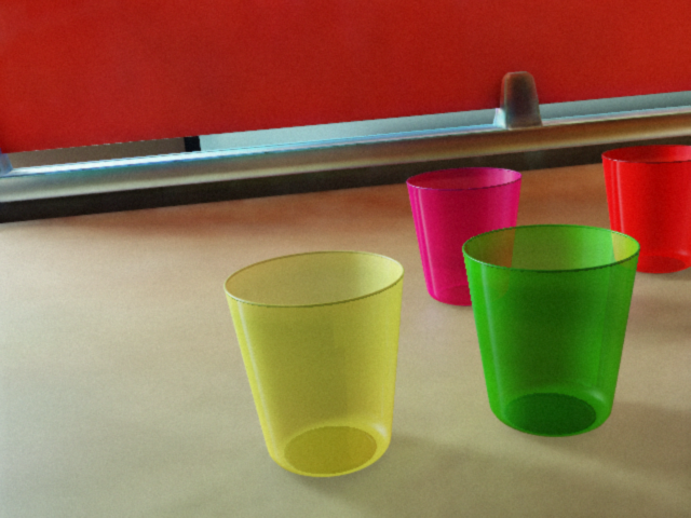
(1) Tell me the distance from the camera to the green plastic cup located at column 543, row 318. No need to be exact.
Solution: It's about 32 cm away.
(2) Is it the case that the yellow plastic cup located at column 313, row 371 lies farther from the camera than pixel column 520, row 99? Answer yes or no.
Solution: no
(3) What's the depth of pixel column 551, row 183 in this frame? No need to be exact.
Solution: That's 90 cm.
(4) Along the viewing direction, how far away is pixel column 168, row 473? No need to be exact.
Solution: Roughly 35 cm.
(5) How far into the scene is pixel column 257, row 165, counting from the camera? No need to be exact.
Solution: It's about 97 cm away.
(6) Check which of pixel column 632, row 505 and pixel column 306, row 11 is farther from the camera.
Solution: Pixel column 306, row 11 sits farther back.
